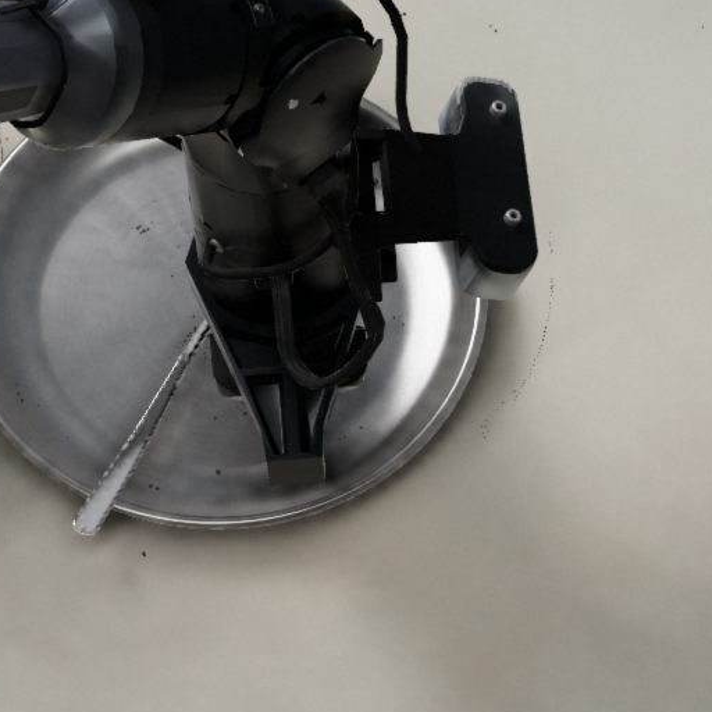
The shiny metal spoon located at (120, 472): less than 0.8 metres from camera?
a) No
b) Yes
a)
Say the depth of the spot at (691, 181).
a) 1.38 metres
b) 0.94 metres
a)
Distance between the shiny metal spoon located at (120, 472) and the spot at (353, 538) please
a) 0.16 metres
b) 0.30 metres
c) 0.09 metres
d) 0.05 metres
c)
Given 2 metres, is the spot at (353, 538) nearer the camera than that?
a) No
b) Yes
b)
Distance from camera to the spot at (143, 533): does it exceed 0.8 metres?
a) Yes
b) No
a)
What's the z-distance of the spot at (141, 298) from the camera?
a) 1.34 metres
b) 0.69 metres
a)
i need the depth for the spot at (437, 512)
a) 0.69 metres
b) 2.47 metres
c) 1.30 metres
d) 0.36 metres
c)
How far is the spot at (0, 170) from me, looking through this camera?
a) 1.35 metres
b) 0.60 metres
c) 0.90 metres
a)
